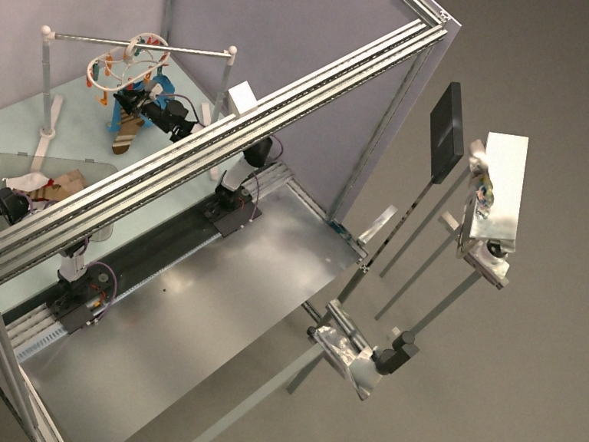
**How far off is the point at (307,232) from whoever took this picture? Give it in centimetres. Return JSON.**
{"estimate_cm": 239}

**How far back from the lens is the white hanger at (129,52)? Give it in centimetres. Return JSON.**
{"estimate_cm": 199}

**Judging from the image, how far is the point at (107,241) from the white hanger at (129,52)? Give it in centimetres. Return JSON.**
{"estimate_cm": 63}

